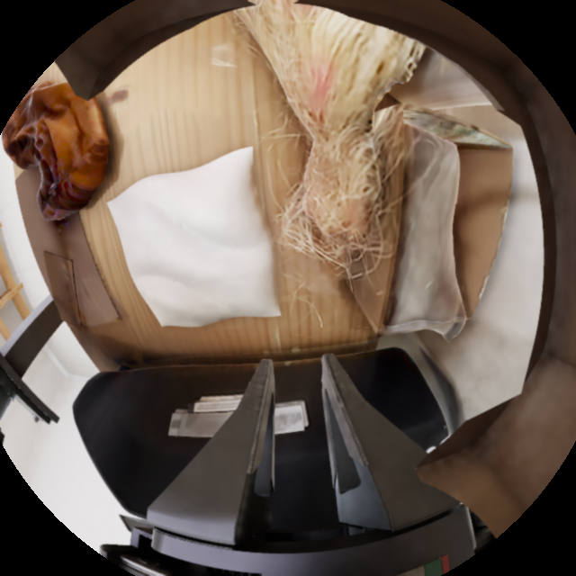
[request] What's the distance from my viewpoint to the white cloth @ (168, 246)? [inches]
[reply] about 6.3 in
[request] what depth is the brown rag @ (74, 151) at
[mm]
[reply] about 88 mm
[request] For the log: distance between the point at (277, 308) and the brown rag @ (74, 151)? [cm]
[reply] about 22.1 cm
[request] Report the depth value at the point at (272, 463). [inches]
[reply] about 2.8 in
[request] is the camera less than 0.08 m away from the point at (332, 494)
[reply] no
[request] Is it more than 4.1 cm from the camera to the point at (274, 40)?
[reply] yes
